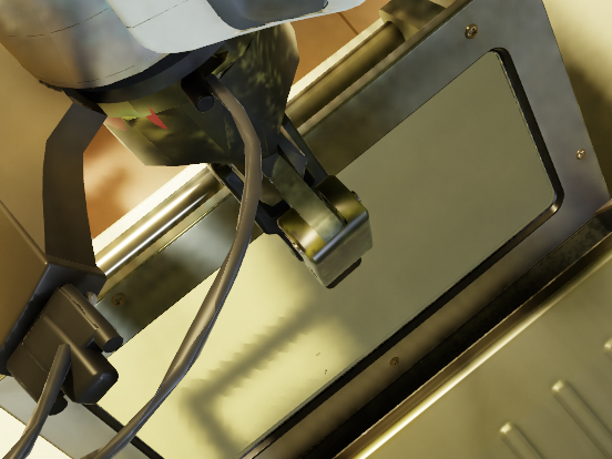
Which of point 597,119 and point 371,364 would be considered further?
point 597,119

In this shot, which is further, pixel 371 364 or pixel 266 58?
pixel 371 364

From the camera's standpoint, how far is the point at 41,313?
22.0cm

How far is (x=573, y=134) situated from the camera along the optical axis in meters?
0.512

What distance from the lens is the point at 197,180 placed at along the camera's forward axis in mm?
463

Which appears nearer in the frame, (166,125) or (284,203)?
(166,125)

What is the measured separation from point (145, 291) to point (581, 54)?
15.37 inches

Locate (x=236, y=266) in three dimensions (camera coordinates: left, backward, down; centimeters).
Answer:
(1.8, -21.6, 0.9)

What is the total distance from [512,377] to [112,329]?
8.19 inches

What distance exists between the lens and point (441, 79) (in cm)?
44.9

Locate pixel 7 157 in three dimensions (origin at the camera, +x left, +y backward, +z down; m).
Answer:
(0.086, -0.244, -0.021)

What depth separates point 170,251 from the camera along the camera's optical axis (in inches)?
16.67

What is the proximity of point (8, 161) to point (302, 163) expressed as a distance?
10.5cm

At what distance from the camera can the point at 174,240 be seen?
42.2 cm

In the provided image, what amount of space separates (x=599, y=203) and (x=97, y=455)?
42.4 centimetres

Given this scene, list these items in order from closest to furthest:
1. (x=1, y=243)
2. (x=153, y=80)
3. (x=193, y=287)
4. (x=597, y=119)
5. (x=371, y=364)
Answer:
1. (x=1, y=243)
2. (x=153, y=80)
3. (x=193, y=287)
4. (x=371, y=364)
5. (x=597, y=119)

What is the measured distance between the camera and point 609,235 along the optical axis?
374mm

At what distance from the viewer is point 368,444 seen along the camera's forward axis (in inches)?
14.28

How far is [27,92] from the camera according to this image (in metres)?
0.262

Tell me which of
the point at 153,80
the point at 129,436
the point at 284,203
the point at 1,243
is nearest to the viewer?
the point at 129,436

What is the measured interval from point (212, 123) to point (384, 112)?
0.181 meters

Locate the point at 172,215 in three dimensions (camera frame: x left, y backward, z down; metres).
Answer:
(0.073, -0.461, -0.008)

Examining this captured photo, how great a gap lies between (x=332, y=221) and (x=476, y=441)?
0.417 ft
